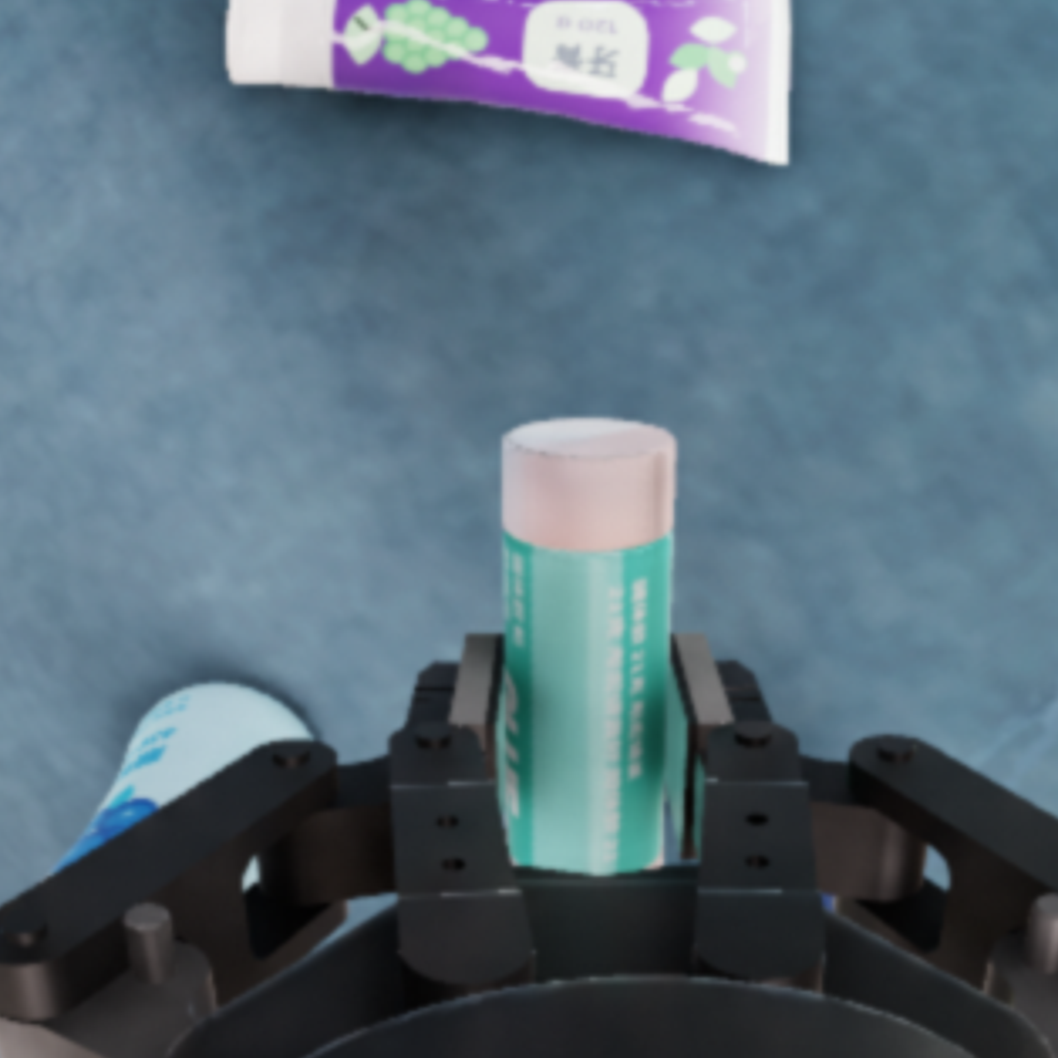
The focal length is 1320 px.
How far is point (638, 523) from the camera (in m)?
0.186
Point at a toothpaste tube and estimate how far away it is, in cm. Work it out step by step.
Position in the image: (699, 38)
Edge pixels: (226, 60), (788, 74)
Size in the image = sqrt((788 - 226)**2 + (74 - 60)**2) = 562 px
Physical size ~ 16.4 cm
Distance = focal length * physical size / size in the image = 1320 * 16.4 / 562 = 38.5 cm
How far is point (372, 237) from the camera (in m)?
0.400
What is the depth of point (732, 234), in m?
0.399
